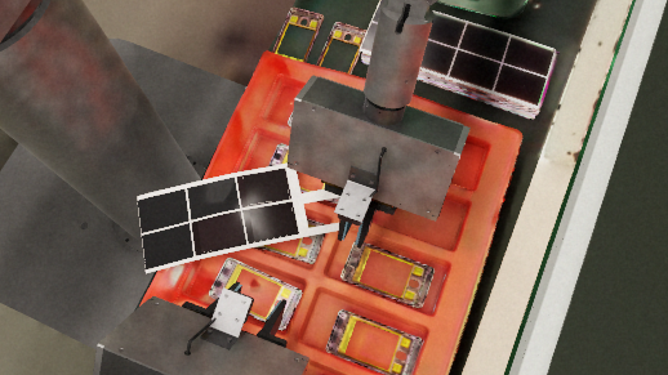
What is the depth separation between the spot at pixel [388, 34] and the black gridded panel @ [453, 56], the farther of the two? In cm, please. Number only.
34.3
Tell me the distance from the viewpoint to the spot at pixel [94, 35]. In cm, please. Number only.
66.9
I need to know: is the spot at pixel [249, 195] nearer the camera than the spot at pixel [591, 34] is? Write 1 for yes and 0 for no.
1
